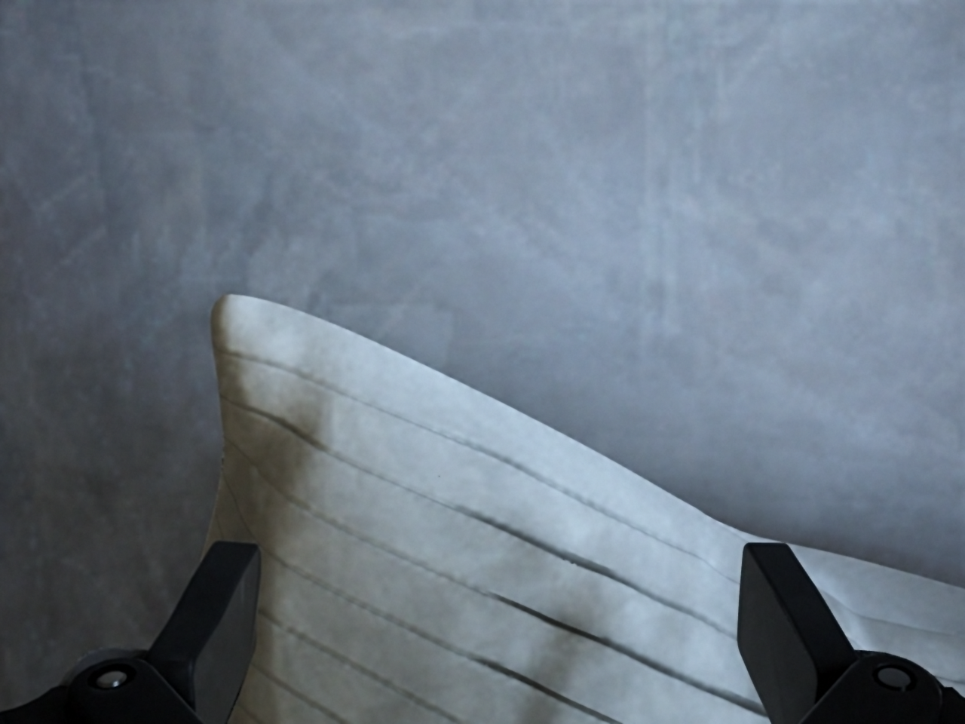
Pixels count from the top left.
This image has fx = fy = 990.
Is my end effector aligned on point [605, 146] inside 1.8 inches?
no
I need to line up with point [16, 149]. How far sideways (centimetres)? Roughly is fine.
left 14 centimetres
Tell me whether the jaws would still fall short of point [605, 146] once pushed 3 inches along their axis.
yes
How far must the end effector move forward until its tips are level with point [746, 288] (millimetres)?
about 135 millimetres
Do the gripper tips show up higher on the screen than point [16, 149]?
no
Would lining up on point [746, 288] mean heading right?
yes
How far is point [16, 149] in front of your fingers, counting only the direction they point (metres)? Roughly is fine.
about 0.14 metres
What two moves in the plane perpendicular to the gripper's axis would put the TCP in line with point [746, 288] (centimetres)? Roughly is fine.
right 8 centimetres and up 2 centimetres
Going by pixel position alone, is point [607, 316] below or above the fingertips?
above
